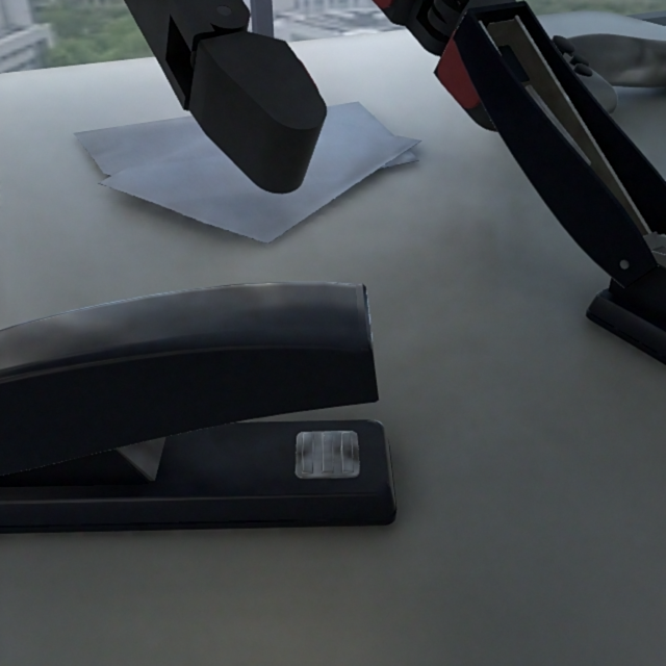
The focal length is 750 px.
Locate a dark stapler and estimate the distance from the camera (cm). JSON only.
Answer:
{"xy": [170, 407], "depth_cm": 16.5}

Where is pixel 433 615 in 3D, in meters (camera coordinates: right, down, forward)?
(0.022, 0.062, 0.163)

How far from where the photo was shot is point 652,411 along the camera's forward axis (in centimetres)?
21.9

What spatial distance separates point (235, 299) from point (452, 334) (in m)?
0.106

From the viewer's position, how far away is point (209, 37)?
0.962 ft

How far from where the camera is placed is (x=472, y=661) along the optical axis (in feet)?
0.505

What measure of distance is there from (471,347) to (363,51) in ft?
1.356

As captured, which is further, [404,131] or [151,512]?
[404,131]

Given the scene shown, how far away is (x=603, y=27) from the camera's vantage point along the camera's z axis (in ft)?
2.143

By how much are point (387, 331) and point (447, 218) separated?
96mm

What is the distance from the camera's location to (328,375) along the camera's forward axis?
160 millimetres

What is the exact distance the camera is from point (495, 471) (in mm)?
200

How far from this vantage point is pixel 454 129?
1.419ft

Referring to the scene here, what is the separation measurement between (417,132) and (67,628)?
33.8cm

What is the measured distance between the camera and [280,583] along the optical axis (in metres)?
0.171

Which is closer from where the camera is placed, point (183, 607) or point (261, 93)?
point (183, 607)

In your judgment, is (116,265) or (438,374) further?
(116,265)

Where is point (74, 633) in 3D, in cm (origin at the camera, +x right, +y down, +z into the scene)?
(-5.5, 6.4, 16.1)
